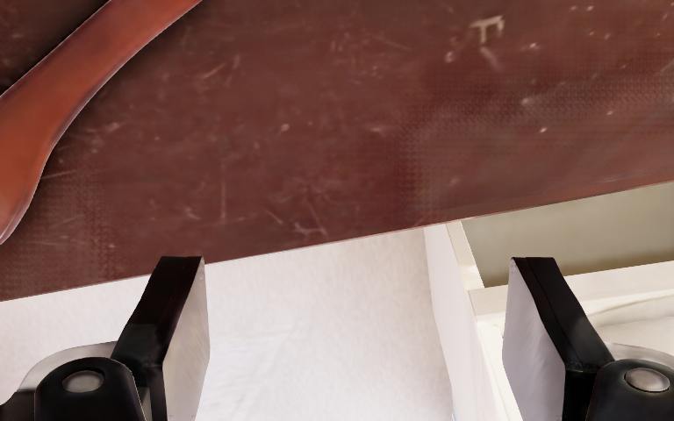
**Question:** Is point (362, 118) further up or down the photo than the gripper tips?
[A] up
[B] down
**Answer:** [A]

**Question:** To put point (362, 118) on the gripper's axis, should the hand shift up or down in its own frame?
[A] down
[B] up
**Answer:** [A]

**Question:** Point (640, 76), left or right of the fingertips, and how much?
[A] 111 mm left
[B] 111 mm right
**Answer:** [B]

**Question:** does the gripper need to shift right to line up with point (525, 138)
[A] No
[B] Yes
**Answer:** [B]

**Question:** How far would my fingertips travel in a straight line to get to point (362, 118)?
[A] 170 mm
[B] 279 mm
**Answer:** [A]

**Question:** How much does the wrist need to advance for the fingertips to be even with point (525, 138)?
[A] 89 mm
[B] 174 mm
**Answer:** [B]

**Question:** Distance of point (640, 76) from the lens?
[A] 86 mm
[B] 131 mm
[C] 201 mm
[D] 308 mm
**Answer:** [D]

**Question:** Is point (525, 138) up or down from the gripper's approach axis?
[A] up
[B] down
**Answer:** [B]

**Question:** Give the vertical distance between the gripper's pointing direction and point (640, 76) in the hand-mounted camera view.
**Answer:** 6 mm up

